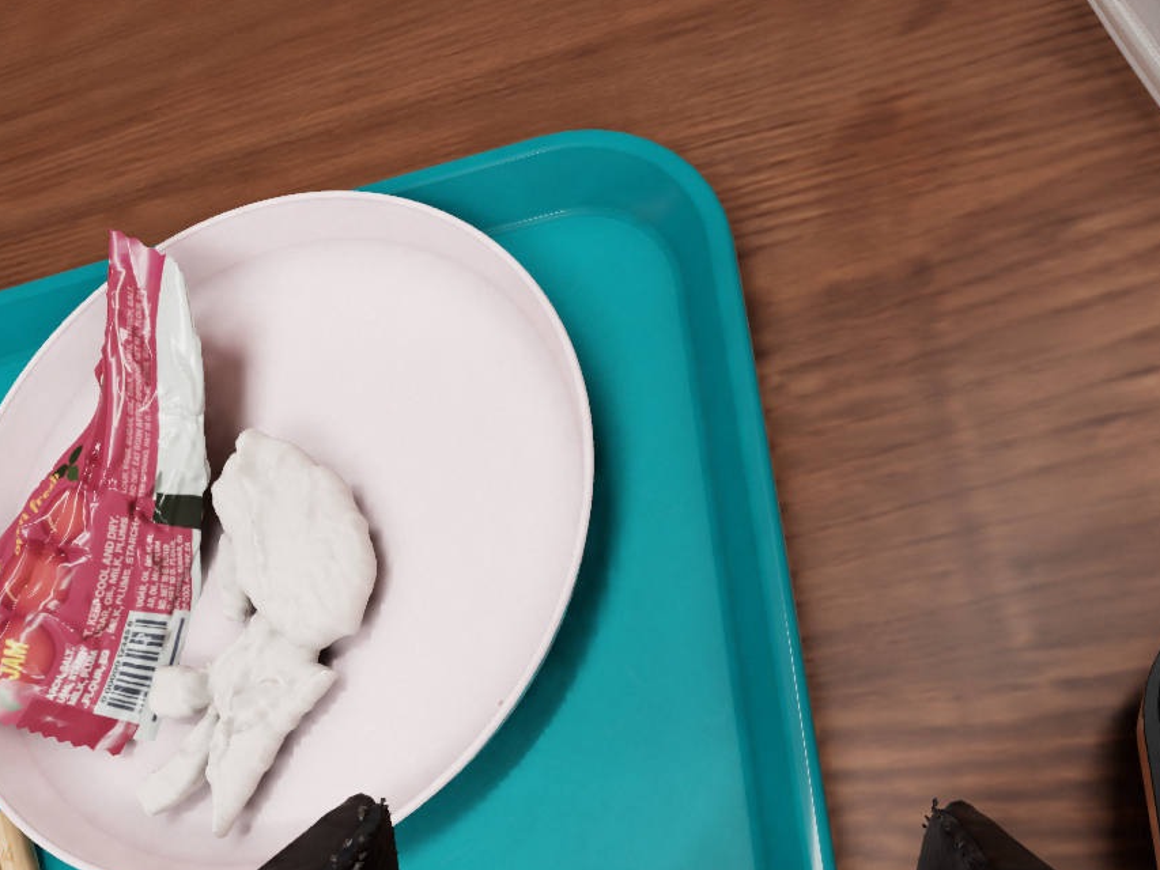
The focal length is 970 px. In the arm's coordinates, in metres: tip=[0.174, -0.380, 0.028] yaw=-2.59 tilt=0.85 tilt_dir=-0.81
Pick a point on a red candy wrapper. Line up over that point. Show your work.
Red candy wrapper: at (75, 562)
Going straight down, the gripper lands at: (780, 869)
Error right in the picture ≈ -0.169 m
Error up in the picture ≈ 0.072 m
Picture right, in the arm's axes = (cos(yaw), sin(yaw)) = (cos(-2.59), sin(-2.59)) = (-0.852, -0.524)
Picture up, in the arm's axes = (-sin(yaw), cos(yaw)) = (0.524, -0.852)
Move = error right * picture right + error up * picture up = -0.169 * (-0.852, -0.524) + 0.072 * (0.524, -0.852) = (0.182, 0.027) m
New position = tip + move = (0.174, -0.380) + (0.182, 0.027) = (0.356, -0.353) m
Distance to move = sqrt(0.182^2 + 0.027^2) = 0.184 m
Lined up before the move (within 0.02 m)? 0.184 >= 0.02, so no
